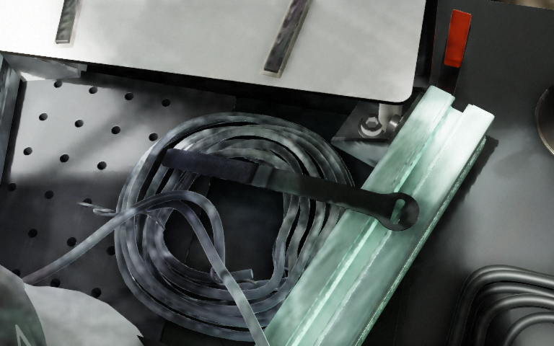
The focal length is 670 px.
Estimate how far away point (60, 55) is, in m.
0.387
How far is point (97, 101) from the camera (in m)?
0.431
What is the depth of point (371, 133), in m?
0.393
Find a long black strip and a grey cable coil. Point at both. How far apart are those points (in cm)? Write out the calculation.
Long black strip: pixel (335, 197), depth ≈ 34.1 cm
Grey cable coil: pixel (130, 245), depth ≈ 36.0 cm
Difference in the image plane ≈ 11.2 cm
Depth difference = 36.0 − 34.1 = 1.9 cm
Distance = √(difference in the image plane² + depth difference²) = √(11.2² + 1.9²) = 11.4 cm
